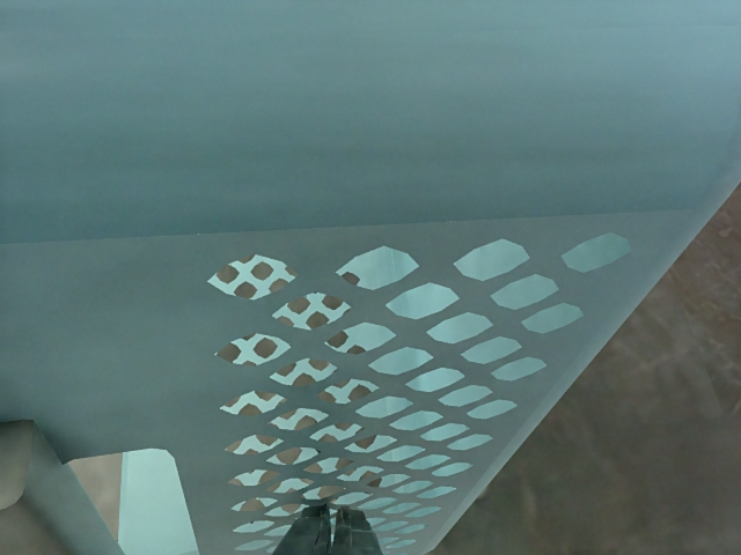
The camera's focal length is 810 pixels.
Is the gripper pointing at point (139, 542) tightly enough, meaning within 4 centimetres?
Answer: No
What's the camera depth reading for point (111, 522), in centimeters?
Answer: ~28.4 centimetres
Point (725, 324) — how far ahead of the fingertips along the approach axis, in centimeters?
Answer: ~14.0 centimetres
